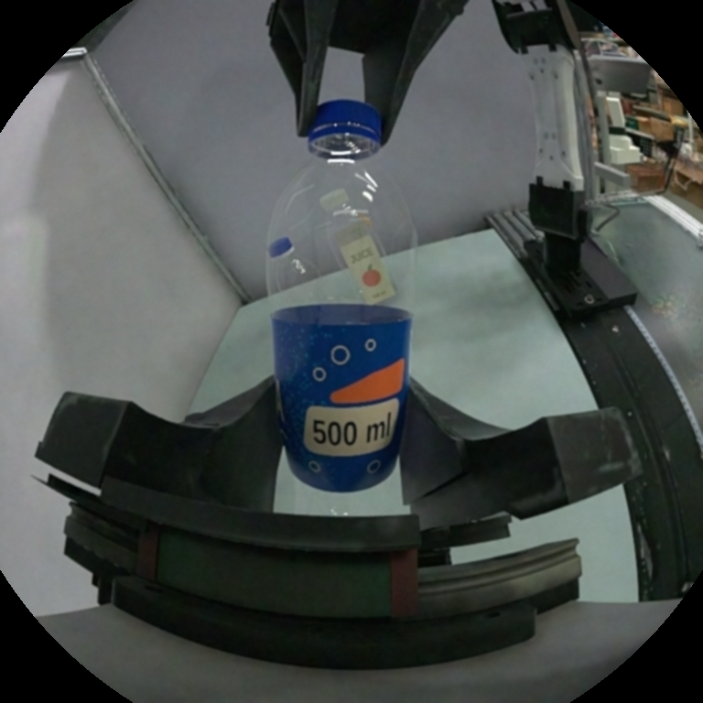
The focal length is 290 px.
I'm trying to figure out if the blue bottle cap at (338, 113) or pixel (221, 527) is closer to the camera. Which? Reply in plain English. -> Pixel (221, 527), it seems.
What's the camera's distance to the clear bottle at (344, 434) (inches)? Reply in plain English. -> Approximately 3.9 inches.
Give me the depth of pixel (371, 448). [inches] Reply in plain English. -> The camera is 4.2 inches from pixel (371, 448).
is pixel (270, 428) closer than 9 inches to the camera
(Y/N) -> Y
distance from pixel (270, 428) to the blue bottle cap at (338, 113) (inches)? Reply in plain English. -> Best guess: 5.0 inches.
